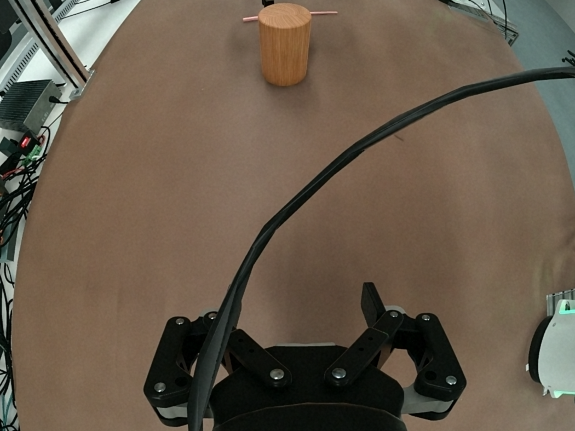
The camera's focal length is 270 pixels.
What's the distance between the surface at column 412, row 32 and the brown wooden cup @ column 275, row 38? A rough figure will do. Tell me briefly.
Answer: Around 42 centimetres, point to point.
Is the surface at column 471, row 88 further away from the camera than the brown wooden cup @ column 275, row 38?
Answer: No
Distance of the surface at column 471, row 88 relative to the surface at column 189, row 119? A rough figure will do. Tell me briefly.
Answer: About 43 centimetres apart.
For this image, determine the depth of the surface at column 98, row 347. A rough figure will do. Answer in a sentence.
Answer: The camera is 30 centimetres from the surface at column 98, row 347.
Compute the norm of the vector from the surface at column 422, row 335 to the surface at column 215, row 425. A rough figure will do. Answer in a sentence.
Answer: I get 12 centimetres.
